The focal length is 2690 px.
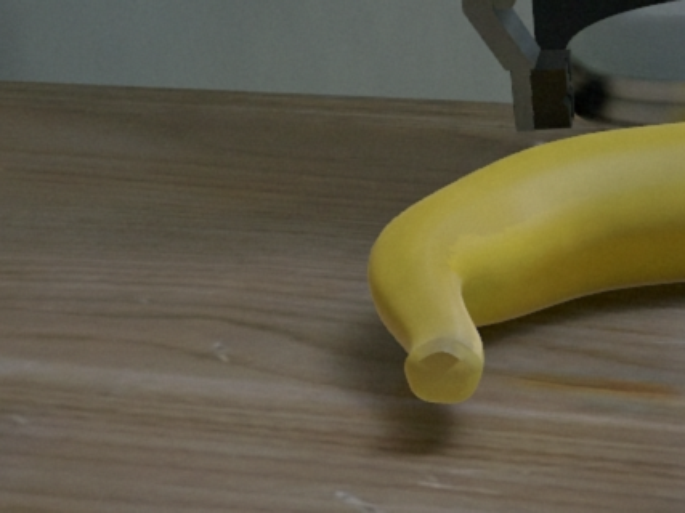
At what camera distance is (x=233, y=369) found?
24.48 inches

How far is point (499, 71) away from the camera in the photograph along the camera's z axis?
79.91 inches

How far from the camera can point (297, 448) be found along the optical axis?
0.58 meters

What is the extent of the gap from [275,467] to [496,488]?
0.05m

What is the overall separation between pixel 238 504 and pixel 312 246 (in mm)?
155

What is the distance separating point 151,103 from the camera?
0.84 metres

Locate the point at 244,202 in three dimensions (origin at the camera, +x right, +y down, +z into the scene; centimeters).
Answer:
(-2.7, -1.5, 73.5)

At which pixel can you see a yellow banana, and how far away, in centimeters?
[437, 292], 58.8 centimeters

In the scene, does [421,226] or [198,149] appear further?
[198,149]

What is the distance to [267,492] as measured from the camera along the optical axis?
1.824 ft

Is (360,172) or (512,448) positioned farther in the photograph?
(360,172)

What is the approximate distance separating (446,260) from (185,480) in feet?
0.27

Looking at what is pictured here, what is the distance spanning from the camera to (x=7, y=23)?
1.46m

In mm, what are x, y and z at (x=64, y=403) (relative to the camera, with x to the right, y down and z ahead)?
(-63, 33, 612)

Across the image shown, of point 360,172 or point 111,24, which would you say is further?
point 111,24

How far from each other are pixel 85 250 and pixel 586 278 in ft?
0.49

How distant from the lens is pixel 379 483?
555 millimetres

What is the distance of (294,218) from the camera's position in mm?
719
